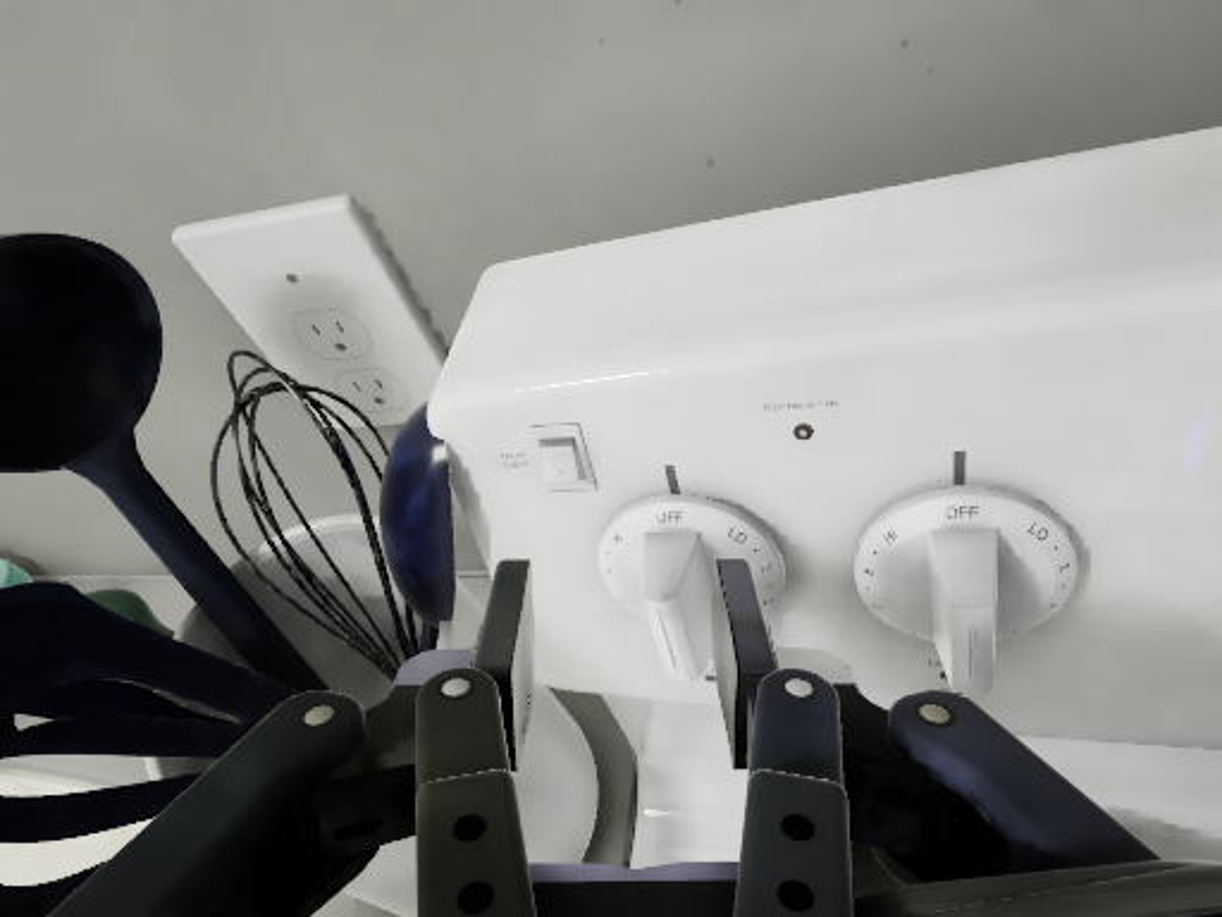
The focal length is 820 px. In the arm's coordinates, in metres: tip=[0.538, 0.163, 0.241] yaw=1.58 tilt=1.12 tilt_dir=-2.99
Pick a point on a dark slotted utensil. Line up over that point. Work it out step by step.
Dark slotted utensil: pixel (63, 634)
Where the gripper would land: (765, 854)
Error right in the picture ≈ -0.132 m
Error up in the picture ≈ 0.005 m
Picture right, in the arm's axes = (cos(yaw), sin(yaw)) = (cos(1.58), sin(1.58)) = (-0.009, 1.000)
Picture up, in the arm's axes = (-sin(yaw), cos(yaw)) = (-1.000, -0.009)
Move = error right * picture right + error up * picture up = -0.132 * (-0.009, 1.000) + 0.005 * (-1.000, -0.009) = (-0.004, -0.132) m
New position = tip + move = (0.538, 0.163) + (-0.004, -0.132) = (0.534, 0.031) m
Length of the move = sqrt((-0.004)^2 + (-0.132)^2) = 0.132 m
Lined up before the move (within 0.02 m)? 0.132 >= 0.02, so no
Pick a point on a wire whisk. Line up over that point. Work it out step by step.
Wire whisk: pixel (349, 629)
Where the gripper would land: (765, 854)
Error right in the picture ≈ -0.126 m
Error up in the picture ≈ 0.056 m
Picture right, in the arm's axes = (cos(yaw), sin(yaw)) = (cos(1.58), sin(1.58)) = (-0.009, 1.000)
Picture up, in the arm's axes = (-sin(yaw), cos(yaw)) = (-1.000, -0.009)
Move = error right * picture right + error up * picture up = -0.126 * (-0.009, 1.000) + 0.056 * (-1.000, -0.009) = (-0.055, -0.127) m
New position = tip + move = (0.538, 0.163) + (-0.055, -0.127) = (0.483, 0.036) m
Length of the move = sqrt((-0.055)^2 + (-0.127)^2) = 0.138 m
Lined up before the move (within 0.02 m)? 0.138 >= 0.02, so no
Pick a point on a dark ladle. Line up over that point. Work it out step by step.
Dark ladle: pixel (79, 318)
Where the gripper would land: (765, 854)
Error right in the picture ≈ -0.196 m
Error up in the picture ≈ 0.139 m
Picture right, in the arm's axes = (cos(yaw), sin(yaw)) = (cos(1.58), sin(1.58)) = (-0.009, 1.000)
Picture up, in the arm's axes = (-sin(yaw), cos(yaw)) = (-1.000, -0.009)
Move = error right * picture right + error up * picture up = -0.196 * (-0.009, 1.000) + 0.139 * (-1.000, -0.009) = (-0.137, -0.197) m
New position = tip + move = (0.538, 0.163) + (-0.137, -0.197) = (0.401, -0.034) m
Length of the move = sqrt((-0.137)^2 + (-0.197)^2) = 0.240 m
Lined up before the move (within 0.02 m)? 0.240 >= 0.02, so no
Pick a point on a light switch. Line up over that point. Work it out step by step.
Light switch: pixel (562, 454)
Where the gripper would land: (765, 854)
Error right in the picture ≈ -0.021 m
Error up in the picture ≈ 0.057 m
Picture right, in the arm's axes = (cos(yaw), sin(yaw)) = (cos(1.58), sin(1.58)) = (-0.009, 1.000)
Picture up, in the arm's axes = (-sin(yaw), cos(yaw)) = (-1.000, -0.009)
Move = error right * picture right + error up * picture up = -0.021 * (-0.009, 1.000) + 0.057 * (-1.000, -0.009) = (-0.057, -0.022) m
New position = tip + move = (0.538, 0.163) + (-0.057, -0.022) = (0.481, 0.141) m
Length of the move = sqrt((-0.057)^2 + (-0.022)^2) = 0.061 m
Lined up before the move (within 0.02 m)? 0.061 >= 0.02, so no
